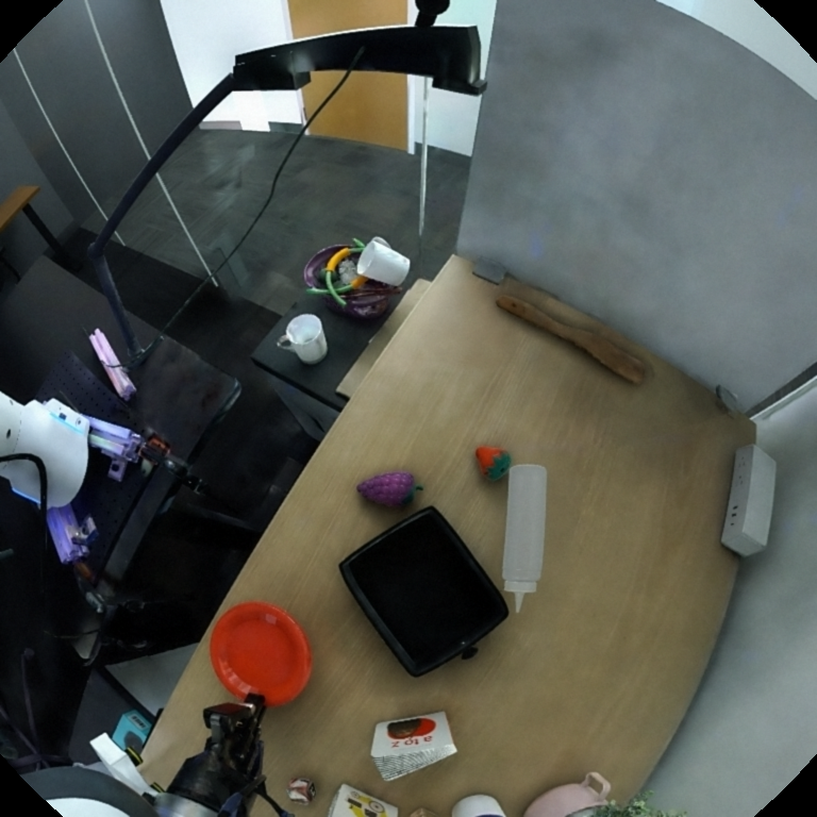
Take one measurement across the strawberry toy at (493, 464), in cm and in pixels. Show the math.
Physical size ≈ 4.3 cm
Opposite edges: (493, 448), (493, 480)
Size in the image = 480 − 448 = 32 px
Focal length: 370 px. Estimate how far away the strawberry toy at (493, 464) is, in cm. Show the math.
Depth = focal length × physical size ÷ size in the image = 370 × 4.3 ÷ 32 = 49.7 cm
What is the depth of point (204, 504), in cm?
117.4
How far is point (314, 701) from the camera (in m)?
0.368
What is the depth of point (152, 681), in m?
0.581
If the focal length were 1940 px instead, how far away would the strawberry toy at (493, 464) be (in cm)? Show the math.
Depth = focal length × physical size ÷ size in the image = 1940 × 4.3 ÷ 32 = 260.7 cm
